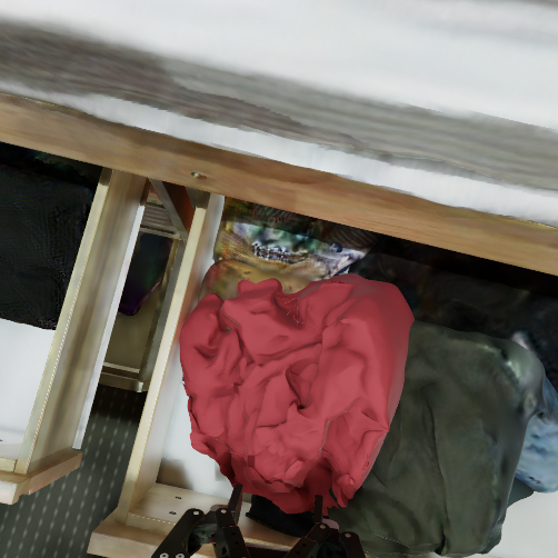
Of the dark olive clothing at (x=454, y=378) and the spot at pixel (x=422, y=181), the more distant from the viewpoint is the dark olive clothing at (x=454, y=378).
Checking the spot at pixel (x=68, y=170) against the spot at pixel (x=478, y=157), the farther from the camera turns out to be the spot at pixel (x=68, y=170).
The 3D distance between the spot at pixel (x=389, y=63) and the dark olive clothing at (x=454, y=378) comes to four hundred forty-four millimetres.
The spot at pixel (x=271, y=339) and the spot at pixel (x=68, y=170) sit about three hundred thirty-six millimetres from each other.
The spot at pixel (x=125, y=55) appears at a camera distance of two hundred fifty-five millimetres.
